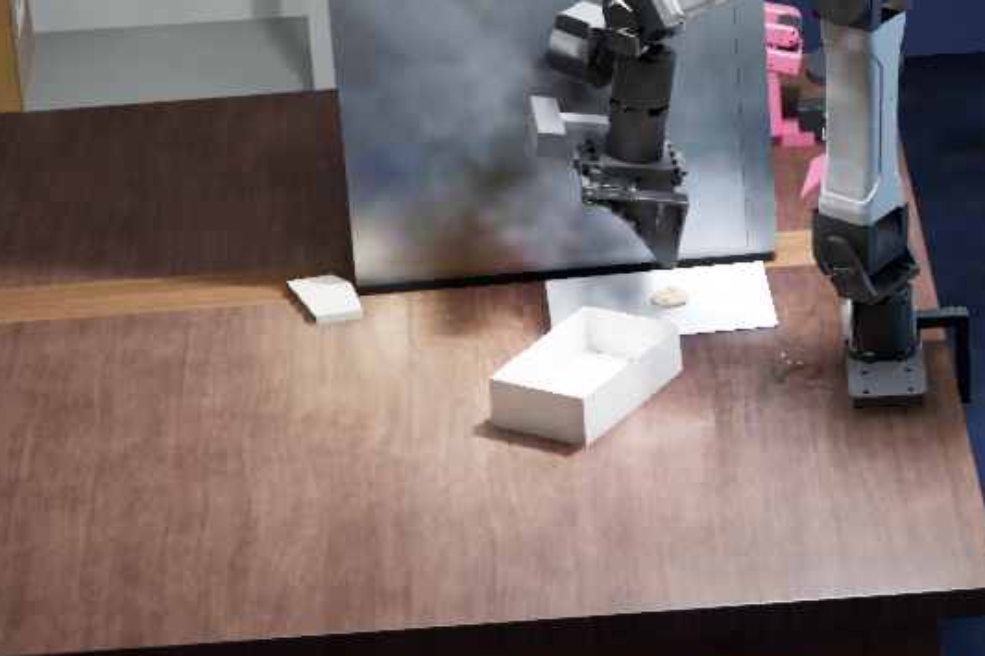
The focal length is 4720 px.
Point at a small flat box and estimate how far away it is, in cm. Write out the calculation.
Position in the image: (320, 307)
Edges: (299, 303), (356, 295)
Apparent size = sqrt((356 - 299)**2 + (303 - 295)**2) = 58 px
Physical size ~ 5.5 cm
Depth = focal length * physical size / apparent size = 4720 * 5.5 / 58 = 447.6 cm
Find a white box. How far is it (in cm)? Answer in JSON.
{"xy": [544, 381], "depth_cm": 437.0}
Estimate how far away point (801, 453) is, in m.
4.212
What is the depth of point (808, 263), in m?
4.573
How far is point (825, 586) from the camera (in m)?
3.987
